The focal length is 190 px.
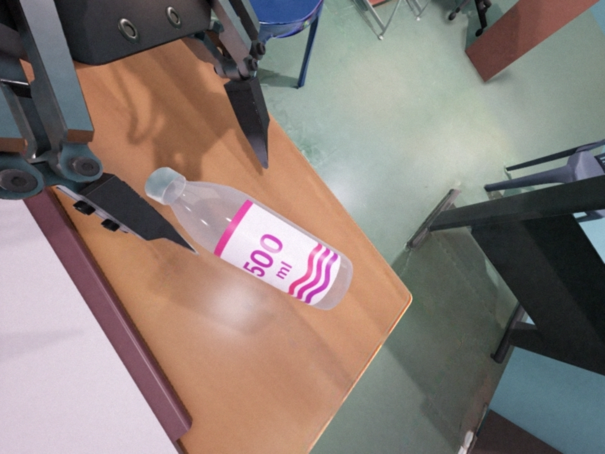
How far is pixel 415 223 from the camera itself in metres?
1.240

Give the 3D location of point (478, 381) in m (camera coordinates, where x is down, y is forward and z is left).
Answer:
(0.978, 1.210, -1.112)

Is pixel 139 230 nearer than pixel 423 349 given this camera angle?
Yes

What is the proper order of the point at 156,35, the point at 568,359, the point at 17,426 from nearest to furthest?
1. the point at 156,35
2. the point at 17,426
3. the point at 568,359

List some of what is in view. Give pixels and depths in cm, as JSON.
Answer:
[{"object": "plastic chair", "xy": [568, 172], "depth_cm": 114.8}, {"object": "clear plastic bottle", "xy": [235, 211], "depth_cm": 15.2}]

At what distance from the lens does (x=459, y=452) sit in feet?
3.588

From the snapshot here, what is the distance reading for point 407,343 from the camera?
1.094 m

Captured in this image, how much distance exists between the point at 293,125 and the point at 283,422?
3.836ft

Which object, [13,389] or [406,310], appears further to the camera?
[406,310]

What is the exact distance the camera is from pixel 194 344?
18.3cm

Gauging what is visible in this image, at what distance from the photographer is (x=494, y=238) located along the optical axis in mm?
992

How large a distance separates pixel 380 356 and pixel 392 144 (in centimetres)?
128.8

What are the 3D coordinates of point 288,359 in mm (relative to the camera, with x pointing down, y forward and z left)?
(143, 207, 16)

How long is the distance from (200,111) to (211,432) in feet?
1.065

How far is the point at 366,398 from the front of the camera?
0.974 meters

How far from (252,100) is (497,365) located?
6.671 ft

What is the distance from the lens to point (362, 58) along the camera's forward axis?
131.1 centimetres

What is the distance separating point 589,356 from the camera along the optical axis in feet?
3.285
